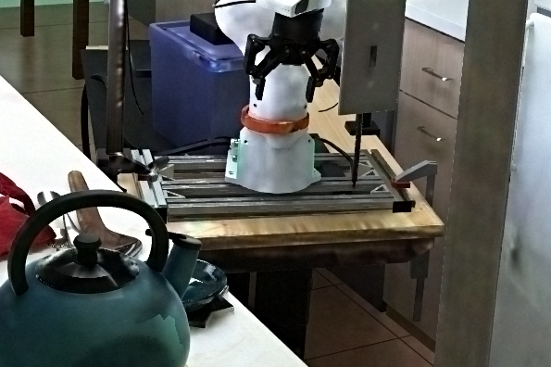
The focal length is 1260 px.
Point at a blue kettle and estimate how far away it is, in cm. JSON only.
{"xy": [144, 324], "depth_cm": 123.1}
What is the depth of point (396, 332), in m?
3.46
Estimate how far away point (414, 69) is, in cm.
331.2
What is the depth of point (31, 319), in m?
1.21
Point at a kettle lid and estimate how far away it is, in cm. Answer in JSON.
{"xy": [82, 268], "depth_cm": 125.8}
